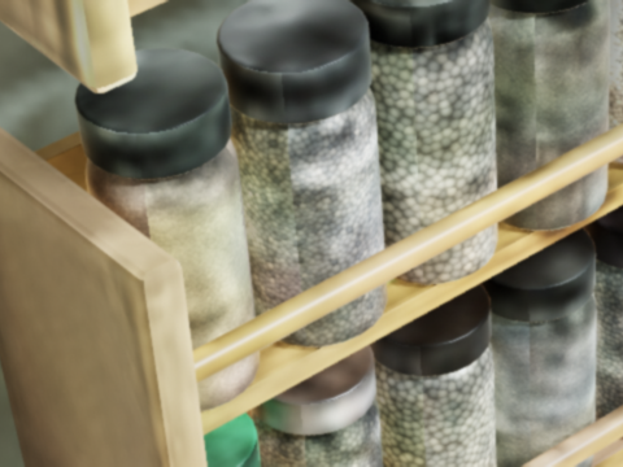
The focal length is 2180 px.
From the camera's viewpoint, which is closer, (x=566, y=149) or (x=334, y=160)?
(x=334, y=160)

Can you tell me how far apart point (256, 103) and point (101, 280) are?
0.07m

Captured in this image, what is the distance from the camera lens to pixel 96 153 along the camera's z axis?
62.0 centimetres

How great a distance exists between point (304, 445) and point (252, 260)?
0.08 meters

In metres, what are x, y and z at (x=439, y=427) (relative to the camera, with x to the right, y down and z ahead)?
(0.044, 0.067, 0.754)

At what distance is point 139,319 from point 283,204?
3.05 inches

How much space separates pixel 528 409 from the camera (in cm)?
78.7

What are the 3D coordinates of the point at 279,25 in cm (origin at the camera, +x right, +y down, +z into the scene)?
(-0.9, -6.2, 64.7)

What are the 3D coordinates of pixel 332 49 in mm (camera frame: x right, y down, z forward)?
(6, -54, 634)

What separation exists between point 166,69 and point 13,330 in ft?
0.35

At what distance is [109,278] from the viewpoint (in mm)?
603

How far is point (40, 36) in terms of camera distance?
1.853 ft

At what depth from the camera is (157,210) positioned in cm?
62.3

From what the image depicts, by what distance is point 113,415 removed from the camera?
0.65 meters

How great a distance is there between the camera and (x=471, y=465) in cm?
77.0

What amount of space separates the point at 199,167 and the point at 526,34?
12.5 cm

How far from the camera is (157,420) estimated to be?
62.3cm

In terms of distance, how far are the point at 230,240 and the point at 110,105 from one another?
56 mm

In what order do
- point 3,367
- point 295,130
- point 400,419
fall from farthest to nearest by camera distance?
1. point 400,419
2. point 3,367
3. point 295,130

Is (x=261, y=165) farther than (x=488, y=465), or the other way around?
(x=488, y=465)

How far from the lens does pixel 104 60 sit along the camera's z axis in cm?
54.7

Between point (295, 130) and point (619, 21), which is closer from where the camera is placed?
point (295, 130)

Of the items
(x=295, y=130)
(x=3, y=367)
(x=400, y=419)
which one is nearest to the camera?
(x=295, y=130)
